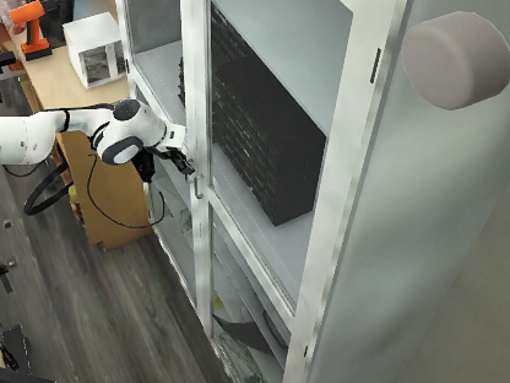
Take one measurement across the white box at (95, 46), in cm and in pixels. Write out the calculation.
Actual size ≈ 26.0 cm
Endpoints: (87, 17), (105, 83)
Size in pixels = sqrt((105 - 87)^2 + (83 - 17)^2) = 68 px
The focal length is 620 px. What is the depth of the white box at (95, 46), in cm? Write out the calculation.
Distance = focal length * actual size / size in pixels = 620 * 26.0 / 68 = 237.1 cm
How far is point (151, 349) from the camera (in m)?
2.706
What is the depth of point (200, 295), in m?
2.443
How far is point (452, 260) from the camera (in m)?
1.540
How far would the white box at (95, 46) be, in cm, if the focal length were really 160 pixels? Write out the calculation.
Distance = focal length * actual size / size in pixels = 160 * 26.0 / 68 = 61.2 cm
